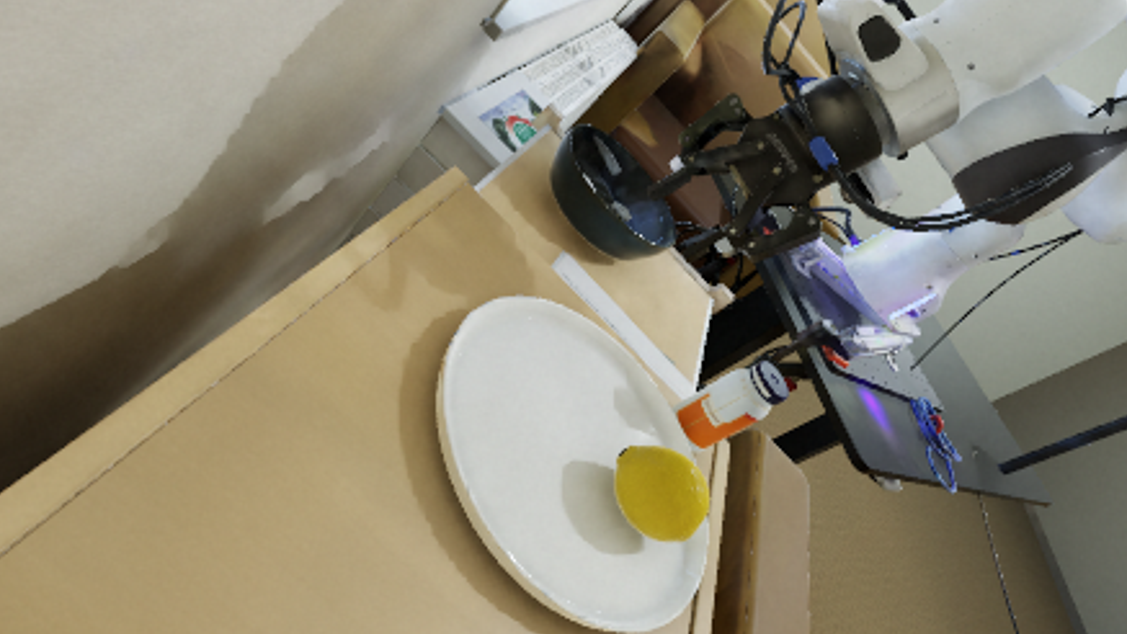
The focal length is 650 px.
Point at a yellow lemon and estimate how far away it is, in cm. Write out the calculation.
Position in the image: (661, 498)
Edge pixels: (661, 446), (661, 540)
Size in pixels = 540 - 446 = 94 px
Actual size ≈ 6.5 cm
Depth = focal length × actual size / size in pixels = 650 × 6.5 / 94 = 44.9 cm
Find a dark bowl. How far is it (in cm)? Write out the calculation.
Position in the image: (622, 235)
Edge pixels: (557, 146), (662, 252)
Size in pixels = √((662 - 557)² + (252 - 146)²) = 149 px
Actual size ≈ 17.2 cm
Depth = focal length × actual size / size in pixels = 650 × 17.2 / 149 = 75.0 cm
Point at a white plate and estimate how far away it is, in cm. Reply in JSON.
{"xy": [542, 369], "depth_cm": 52.3}
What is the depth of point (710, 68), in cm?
217.9
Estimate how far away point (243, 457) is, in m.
0.33
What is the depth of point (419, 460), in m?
0.40
